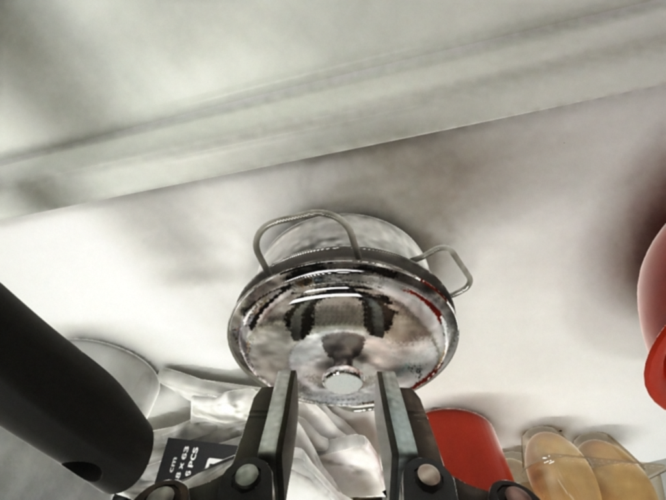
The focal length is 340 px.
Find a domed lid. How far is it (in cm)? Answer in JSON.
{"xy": [363, 323], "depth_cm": 12.3}
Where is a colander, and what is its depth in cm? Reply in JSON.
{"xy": [255, 237], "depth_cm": 11.9}
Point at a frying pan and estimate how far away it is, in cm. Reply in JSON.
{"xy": [70, 427], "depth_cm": 10.4}
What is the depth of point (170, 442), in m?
0.23
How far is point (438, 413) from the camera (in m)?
0.26
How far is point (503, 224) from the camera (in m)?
0.16
